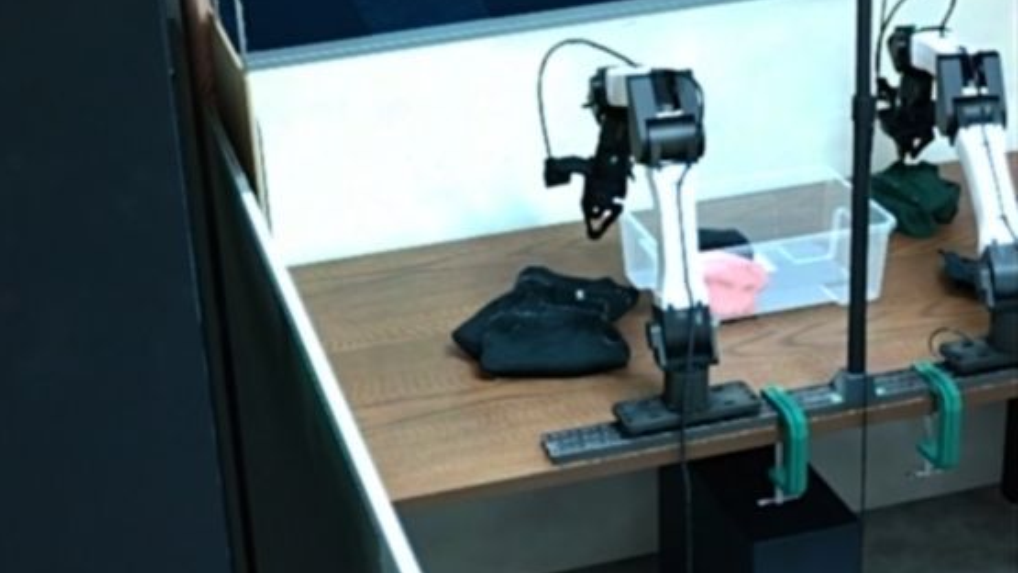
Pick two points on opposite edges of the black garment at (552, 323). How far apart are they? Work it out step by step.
Actual size ≈ 22.7 cm
Edge pixels: (466, 319), (614, 326)
Size in the image = √((614 − 466)² + (326 − 319)²) = 148 px
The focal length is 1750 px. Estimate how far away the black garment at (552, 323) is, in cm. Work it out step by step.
Depth = focal length × actual size / size in the image = 1750 × 22.7 / 148 = 268.4 cm
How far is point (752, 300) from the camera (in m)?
2.74
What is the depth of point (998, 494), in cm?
359.4
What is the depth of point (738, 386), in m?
2.47
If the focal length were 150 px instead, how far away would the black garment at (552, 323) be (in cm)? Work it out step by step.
Depth = focal length × actual size / size in the image = 150 × 22.7 / 148 = 23.0 cm
